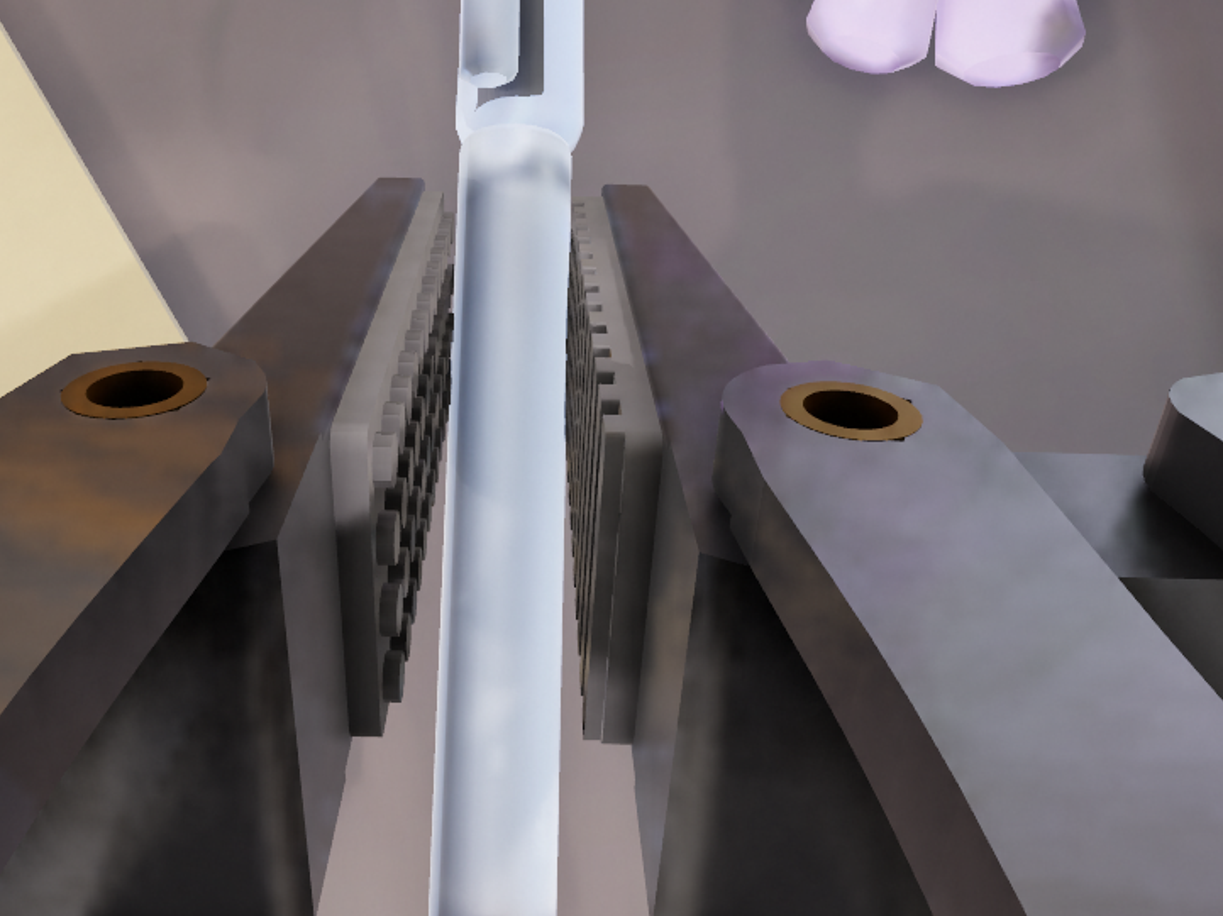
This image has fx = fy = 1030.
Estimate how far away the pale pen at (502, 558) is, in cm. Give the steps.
Actual span ≈ 1.2 cm
Endpoints: (444, 557), (564, 560)
Span in pixels = √((564 - 444)² + (560 - 557)²) = 120 px
Distance from the camera = focal length · actual span / span in pixels = 1030 · 1.2 / 120 = 10.3 cm
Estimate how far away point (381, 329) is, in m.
0.07
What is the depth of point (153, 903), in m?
0.05
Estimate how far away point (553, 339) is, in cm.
10.3
